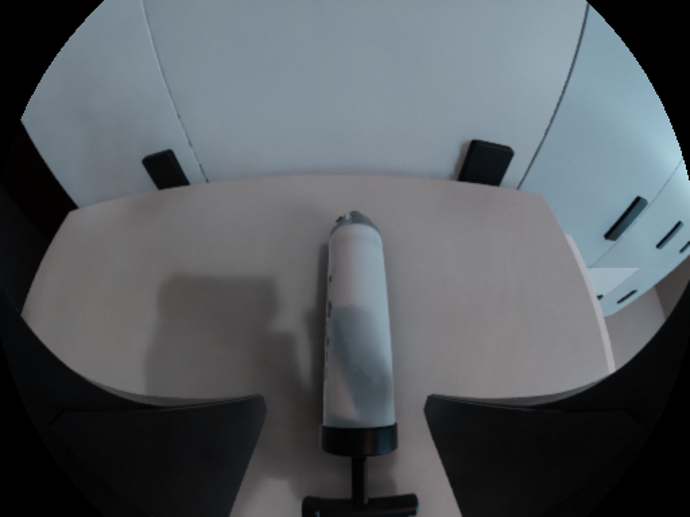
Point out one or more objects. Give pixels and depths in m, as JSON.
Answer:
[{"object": "air pump", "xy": [349, 358], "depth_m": 0.104}]

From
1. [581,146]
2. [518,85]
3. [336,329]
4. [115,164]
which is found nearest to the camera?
[336,329]

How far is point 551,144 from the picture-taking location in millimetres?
183

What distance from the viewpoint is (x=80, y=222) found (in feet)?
0.73

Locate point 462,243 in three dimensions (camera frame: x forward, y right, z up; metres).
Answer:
(0.182, 0.096, 0.013)

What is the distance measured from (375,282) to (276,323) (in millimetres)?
70

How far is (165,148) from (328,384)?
0.981ft

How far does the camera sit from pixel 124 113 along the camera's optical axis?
0.16 m

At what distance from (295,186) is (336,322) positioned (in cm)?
15.1

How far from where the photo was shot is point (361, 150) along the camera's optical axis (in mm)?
228

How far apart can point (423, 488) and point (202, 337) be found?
0.560 ft

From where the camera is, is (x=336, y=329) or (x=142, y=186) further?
(x=142, y=186)

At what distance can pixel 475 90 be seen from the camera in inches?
6.26

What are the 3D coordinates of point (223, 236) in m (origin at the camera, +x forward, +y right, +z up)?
(0.191, -0.105, 0.019)

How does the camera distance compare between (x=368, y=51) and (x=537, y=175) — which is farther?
(x=537, y=175)

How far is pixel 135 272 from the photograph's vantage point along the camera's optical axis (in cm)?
17.1

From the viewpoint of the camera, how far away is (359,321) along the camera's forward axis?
11.3 cm

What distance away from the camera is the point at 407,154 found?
22.8 cm
